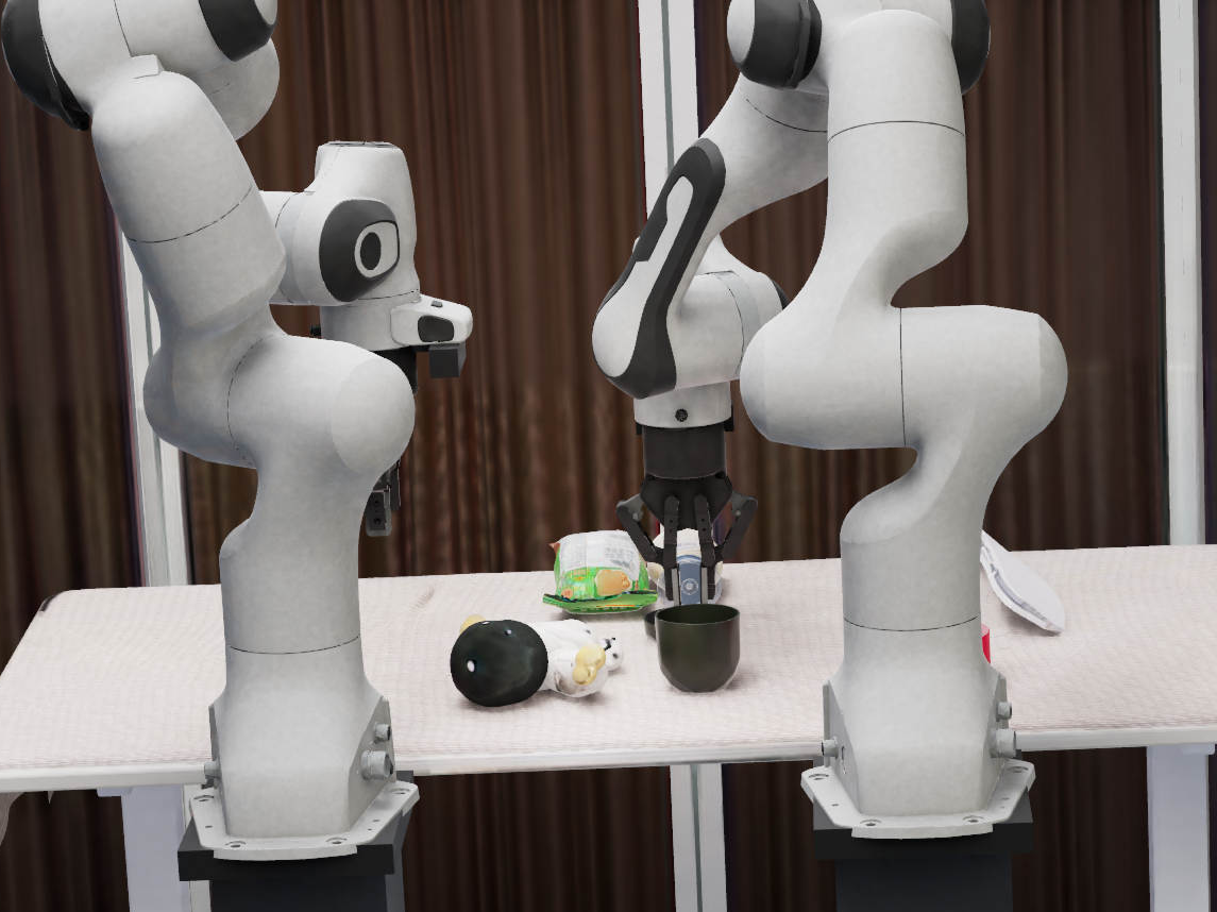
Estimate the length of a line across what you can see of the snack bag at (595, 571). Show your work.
Physical size ≈ 9.1 cm
Edge pixels: (553, 574), (647, 569)
Apparent size = √((647 − 553)² + (574 − 569)²) = 94 px
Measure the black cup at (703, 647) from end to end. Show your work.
Physical size ≈ 7.4 cm
Edge pixels: (656, 649), (740, 646)
Apparent size = √((740 − 656)² + (649 − 646)²) = 84 px
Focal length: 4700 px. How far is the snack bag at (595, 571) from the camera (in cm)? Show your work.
Depth = focal length × physical size ÷ apparent size = 4700 × 9.1 ÷ 94 = 455.0 cm
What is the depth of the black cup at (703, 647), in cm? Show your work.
Depth = focal length × physical size ÷ apparent size = 4700 × 7.4 ÷ 84 = 414.0 cm
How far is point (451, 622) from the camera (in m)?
4.441
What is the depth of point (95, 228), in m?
4.803
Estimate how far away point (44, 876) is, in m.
4.913
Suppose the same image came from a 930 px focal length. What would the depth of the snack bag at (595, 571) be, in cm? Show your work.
Depth = focal length × physical size ÷ apparent size = 930 × 9.1 ÷ 94 = 90.0 cm
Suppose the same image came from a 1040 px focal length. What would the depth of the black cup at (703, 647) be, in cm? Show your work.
Depth = focal length × physical size ÷ apparent size = 1040 × 7.4 ÷ 84 = 91.6 cm
